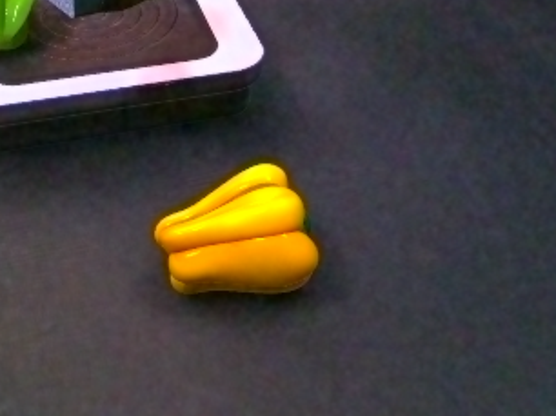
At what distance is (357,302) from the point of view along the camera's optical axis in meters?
0.351

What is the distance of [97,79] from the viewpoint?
40.2 centimetres

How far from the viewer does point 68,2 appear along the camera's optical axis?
31.1 cm

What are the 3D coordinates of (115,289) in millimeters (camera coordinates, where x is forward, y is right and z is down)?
(350, -66, 33)

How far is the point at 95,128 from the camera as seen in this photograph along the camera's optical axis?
16.32 inches

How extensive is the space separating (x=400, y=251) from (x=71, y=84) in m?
0.169

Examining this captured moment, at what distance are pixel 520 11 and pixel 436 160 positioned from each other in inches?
6.48

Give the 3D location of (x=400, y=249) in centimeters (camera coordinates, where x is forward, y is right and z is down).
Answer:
(37.5, 5.2, 1.8)

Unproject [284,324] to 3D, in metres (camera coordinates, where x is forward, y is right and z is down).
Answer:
(0.341, 0.002, 0.046)

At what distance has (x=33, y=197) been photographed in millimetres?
389

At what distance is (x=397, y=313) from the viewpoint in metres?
0.348

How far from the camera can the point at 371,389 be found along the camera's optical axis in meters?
0.320

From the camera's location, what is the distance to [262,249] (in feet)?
1.051

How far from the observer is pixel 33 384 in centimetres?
31.4
